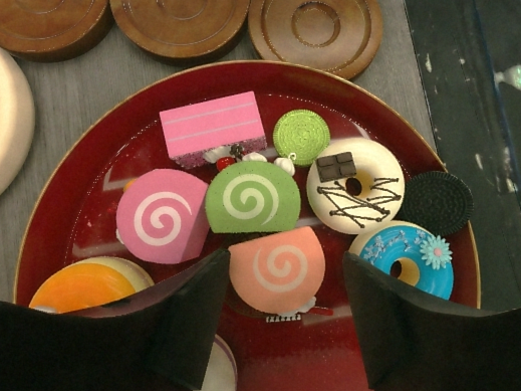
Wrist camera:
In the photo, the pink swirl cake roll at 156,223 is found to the left of the gripper.
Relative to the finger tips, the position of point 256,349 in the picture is lower.
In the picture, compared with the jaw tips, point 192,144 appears higher.
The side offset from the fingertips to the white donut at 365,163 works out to 5.2cm right.
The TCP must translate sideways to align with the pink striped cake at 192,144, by 6.4cm left.
